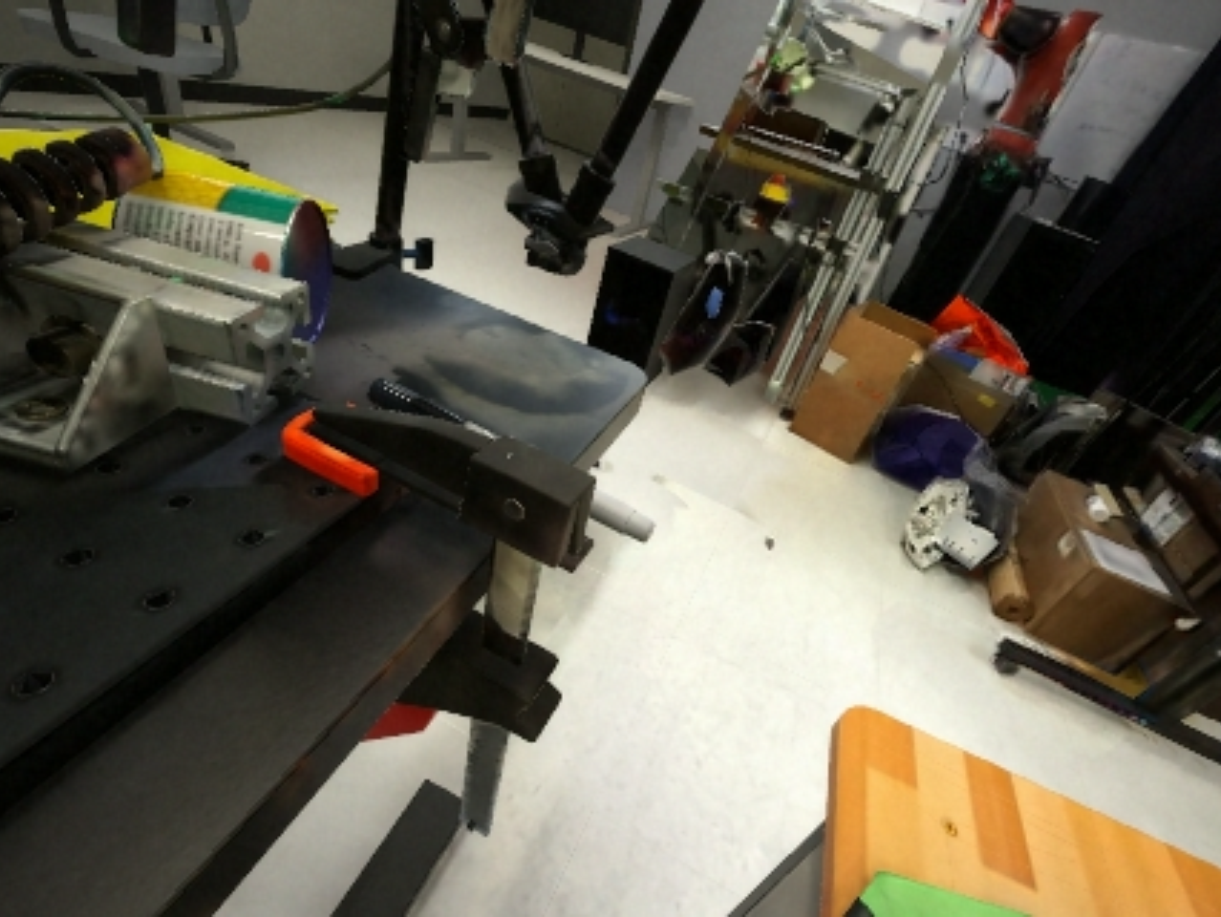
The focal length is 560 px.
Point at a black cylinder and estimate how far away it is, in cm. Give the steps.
Location: (101, 170)
Opposite edges: (15, 152), (39, 240)
Apparent span = √((39 − 15)² + (240 − 152)²) = 91 px
True span ≈ 2.7 cm
Distance = focal length × true span ÷ apparent span = 560 × 2.7 ÷ 91 = 16.6 cm
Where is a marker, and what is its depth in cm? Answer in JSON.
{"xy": [603, 508], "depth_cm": 21.1}
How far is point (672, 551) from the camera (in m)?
1.25
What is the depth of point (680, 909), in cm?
72.4
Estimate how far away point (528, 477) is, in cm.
15.9
